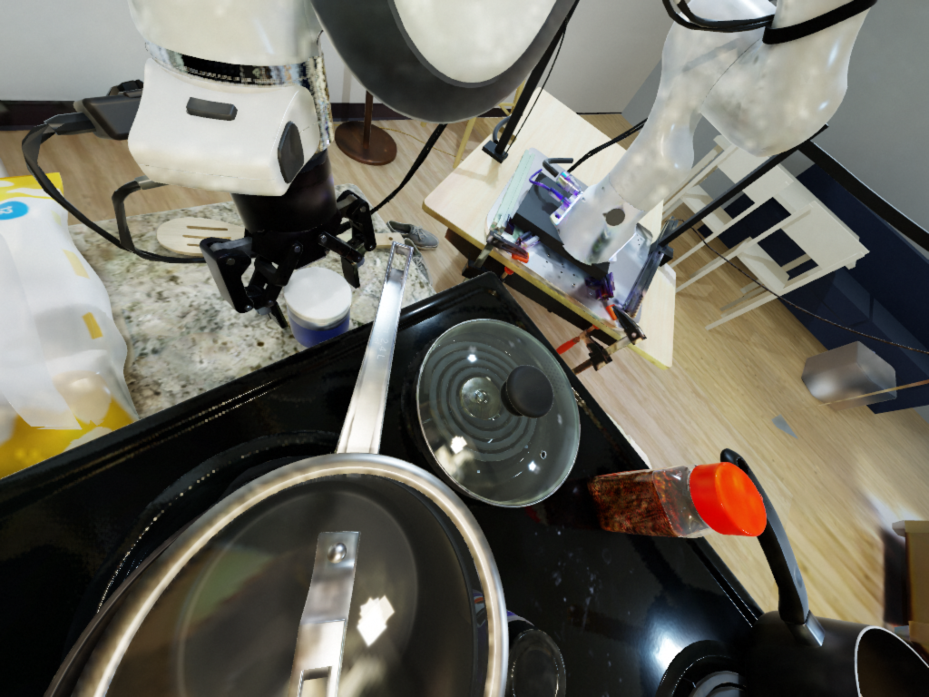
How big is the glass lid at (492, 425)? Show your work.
True size ~ 19.9 cm
Endpoints: (469, 497), (524, 330)
Apparent size = sqrt((524 - 469)**2 + (497 - 330)**2) = 176 px
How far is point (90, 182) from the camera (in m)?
1.189
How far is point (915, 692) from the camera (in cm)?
32.1
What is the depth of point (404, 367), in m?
0.350
